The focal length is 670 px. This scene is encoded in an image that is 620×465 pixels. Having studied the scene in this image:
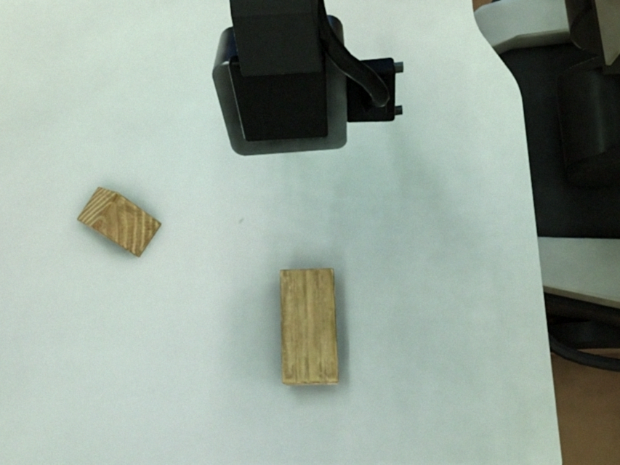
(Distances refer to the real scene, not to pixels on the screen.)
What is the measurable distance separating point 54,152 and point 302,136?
0.246 meters

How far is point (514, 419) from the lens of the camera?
1.178 ft

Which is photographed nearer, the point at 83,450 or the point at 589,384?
the point at 83,450

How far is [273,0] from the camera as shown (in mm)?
189

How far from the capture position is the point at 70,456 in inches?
14.37

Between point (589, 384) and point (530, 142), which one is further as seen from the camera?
point (589, 384)

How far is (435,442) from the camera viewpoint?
358 millimetres

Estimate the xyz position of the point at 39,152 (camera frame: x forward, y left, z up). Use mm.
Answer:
(414, 170, 51)

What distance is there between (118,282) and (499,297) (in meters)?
0.220

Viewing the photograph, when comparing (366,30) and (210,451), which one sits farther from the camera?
(366,30)

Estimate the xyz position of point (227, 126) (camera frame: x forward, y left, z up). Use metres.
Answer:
(0.229, 0.029, 0.037)

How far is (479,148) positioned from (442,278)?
3.27 inches

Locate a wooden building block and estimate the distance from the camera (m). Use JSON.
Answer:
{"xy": [305, 298], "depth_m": 0.352}

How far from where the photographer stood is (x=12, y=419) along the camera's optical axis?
37.2cm

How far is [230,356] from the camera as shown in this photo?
0.375m

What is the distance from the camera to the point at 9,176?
1.348 ft

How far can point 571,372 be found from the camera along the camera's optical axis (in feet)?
3.582

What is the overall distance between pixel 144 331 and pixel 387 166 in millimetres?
173
